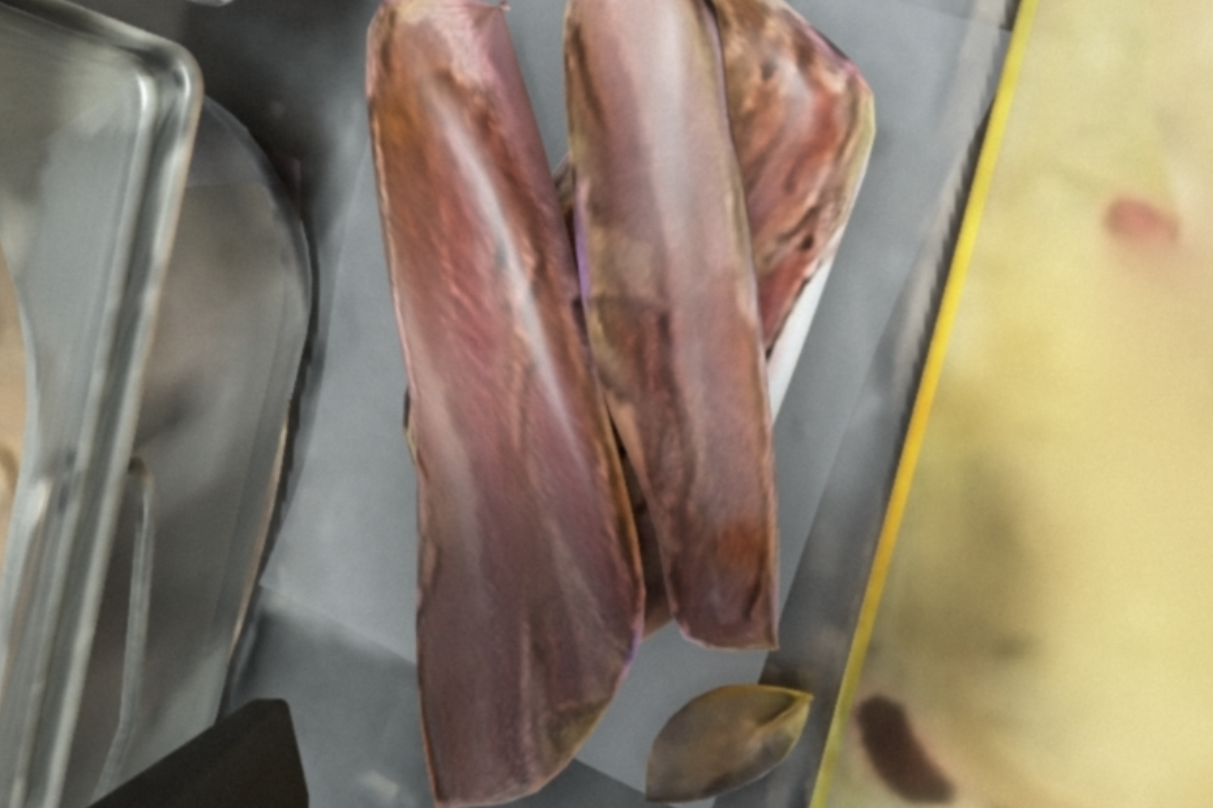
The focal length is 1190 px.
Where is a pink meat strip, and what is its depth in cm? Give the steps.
Location: (527, 590)
Edge pixels: (411, 407), (603, 391)
Apparent size = √((603 - 411)² + (407 - 391)²) = 193 px
True size ≈ 4.0 cm
Depth = focal length × true size / apparent size = 1190 × 4.0 / 193 = 24.7 cm
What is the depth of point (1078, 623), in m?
0.243
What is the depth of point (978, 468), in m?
0.244
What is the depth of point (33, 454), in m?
0.202
